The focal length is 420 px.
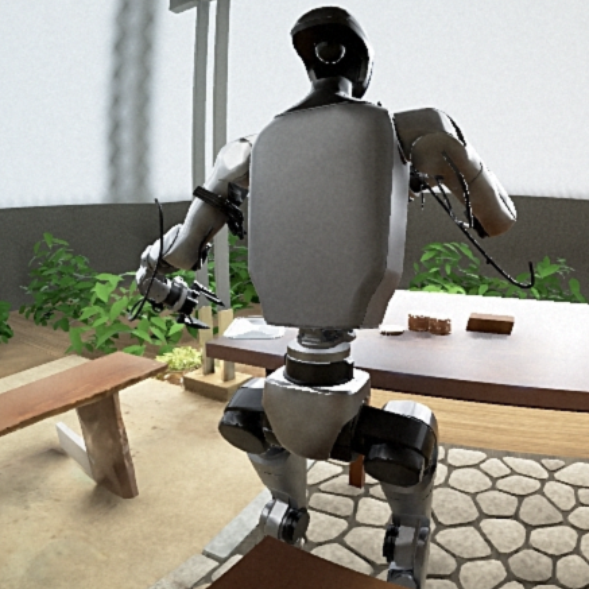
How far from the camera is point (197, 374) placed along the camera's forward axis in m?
2.387

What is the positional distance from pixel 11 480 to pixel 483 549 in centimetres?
177.3

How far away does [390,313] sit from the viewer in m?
1.024

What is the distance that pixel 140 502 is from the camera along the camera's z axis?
52.56 inches

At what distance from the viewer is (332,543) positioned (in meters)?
1.131

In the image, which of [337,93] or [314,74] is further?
[314,74]

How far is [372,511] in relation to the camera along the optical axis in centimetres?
127.0

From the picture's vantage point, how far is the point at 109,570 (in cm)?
98.0

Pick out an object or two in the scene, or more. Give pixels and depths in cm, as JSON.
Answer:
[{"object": "clear plastic container lid", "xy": [250, 325], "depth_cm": 92.6}, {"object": "brown block", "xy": [495, 320], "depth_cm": 80.9}]

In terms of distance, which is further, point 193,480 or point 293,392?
point 193,480

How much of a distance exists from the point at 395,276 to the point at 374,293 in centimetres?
5.6

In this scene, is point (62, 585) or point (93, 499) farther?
point (93, 499)

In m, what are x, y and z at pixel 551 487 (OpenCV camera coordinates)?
(0.965, 0.729, 1.254)

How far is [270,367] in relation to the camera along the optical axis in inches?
29.27

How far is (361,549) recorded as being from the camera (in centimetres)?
109.7

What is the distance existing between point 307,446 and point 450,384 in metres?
0.242

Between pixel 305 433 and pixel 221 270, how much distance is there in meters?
1.758

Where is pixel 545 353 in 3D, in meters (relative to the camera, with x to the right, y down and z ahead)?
(0.463, 0.110, 0.674)
